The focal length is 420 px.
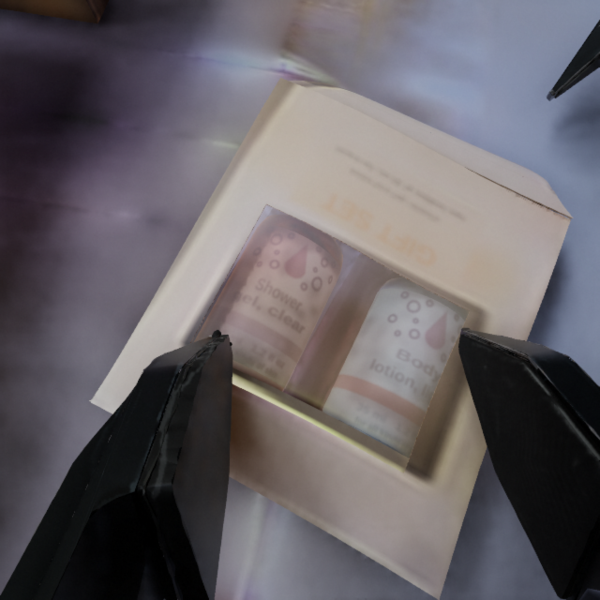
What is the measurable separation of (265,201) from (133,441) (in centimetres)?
7.5

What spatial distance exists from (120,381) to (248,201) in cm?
5.7

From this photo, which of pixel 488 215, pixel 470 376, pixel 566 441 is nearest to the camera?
pixel 566 441

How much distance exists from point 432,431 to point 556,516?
0.123 feet

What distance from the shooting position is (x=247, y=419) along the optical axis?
0.326ft

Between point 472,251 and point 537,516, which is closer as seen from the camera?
point 537,516

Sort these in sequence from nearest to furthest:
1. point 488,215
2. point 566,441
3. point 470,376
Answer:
point 566,441 → point 470,376 → point 488,215

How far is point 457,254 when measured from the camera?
113 millimetres

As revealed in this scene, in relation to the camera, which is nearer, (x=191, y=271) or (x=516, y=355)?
(x=516, y=355)

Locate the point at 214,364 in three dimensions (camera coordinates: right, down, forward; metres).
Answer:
(-0.017, 0.012, 0.082)

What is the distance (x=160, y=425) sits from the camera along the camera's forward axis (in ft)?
0.20

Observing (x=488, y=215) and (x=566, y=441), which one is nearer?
(x=566, y=441)

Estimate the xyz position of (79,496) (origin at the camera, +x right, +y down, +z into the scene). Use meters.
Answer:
(-0.030, 0.027, 0.058)

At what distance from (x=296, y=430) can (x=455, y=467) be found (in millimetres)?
37

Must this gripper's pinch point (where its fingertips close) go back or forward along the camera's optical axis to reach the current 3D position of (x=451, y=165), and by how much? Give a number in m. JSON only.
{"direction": "forward", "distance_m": 0.018}

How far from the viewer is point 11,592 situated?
0.156 feet

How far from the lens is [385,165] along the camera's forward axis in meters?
0.12

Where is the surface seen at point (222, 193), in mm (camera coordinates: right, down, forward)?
(-21, -29, 118)

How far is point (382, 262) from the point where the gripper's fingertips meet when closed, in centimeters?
2.4

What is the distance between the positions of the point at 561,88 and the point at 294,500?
0.520 feet

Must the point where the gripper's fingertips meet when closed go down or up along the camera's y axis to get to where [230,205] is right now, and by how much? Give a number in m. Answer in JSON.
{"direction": "up", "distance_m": 0.036}

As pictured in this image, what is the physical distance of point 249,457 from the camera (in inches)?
3.81

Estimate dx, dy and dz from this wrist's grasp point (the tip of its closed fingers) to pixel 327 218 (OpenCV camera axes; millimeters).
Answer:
(-3, -32, 10)

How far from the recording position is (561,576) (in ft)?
0.21

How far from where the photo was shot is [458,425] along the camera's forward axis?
0.329ft

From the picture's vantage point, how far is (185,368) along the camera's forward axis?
73 mm
